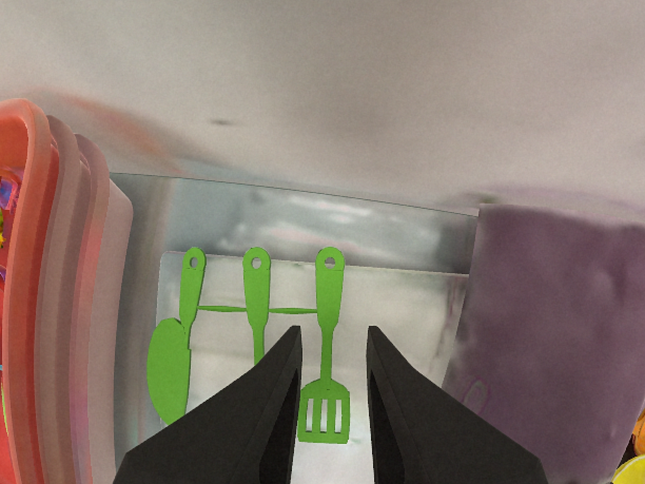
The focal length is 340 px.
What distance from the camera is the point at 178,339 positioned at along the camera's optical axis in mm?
123

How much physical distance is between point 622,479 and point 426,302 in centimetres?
17.8

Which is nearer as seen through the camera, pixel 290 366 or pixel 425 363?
pixel 290 366

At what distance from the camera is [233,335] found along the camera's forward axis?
125 millimetres

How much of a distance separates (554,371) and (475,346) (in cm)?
3.2

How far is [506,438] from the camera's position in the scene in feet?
0.147

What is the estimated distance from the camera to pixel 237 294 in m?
0.128

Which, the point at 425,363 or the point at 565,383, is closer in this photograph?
the point at 565,383

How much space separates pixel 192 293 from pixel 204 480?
0.095 m

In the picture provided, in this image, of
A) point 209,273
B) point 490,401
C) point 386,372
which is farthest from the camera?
point 209,273

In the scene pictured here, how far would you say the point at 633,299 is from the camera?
78 millimetres

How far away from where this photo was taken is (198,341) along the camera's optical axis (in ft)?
0.411

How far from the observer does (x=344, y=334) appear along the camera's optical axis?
124 millimetres

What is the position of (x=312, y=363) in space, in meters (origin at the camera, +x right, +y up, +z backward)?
(-0.004, -0.046, -0.123)

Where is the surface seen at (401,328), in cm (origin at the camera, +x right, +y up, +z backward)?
(3.0, -3.3, -12.3)

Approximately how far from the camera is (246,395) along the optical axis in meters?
0.064

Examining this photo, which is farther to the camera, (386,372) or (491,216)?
(491,216)

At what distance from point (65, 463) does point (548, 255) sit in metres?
0.190

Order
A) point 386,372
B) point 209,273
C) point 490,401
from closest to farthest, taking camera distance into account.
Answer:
point 386,372
point 490,401
point 209,273

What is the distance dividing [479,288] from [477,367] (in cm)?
3.0

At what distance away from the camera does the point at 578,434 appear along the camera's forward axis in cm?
7.9

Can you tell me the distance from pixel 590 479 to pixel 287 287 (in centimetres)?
13.8

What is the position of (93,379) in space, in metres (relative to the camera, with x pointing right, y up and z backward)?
(-0.093, -0.055, -0.107)
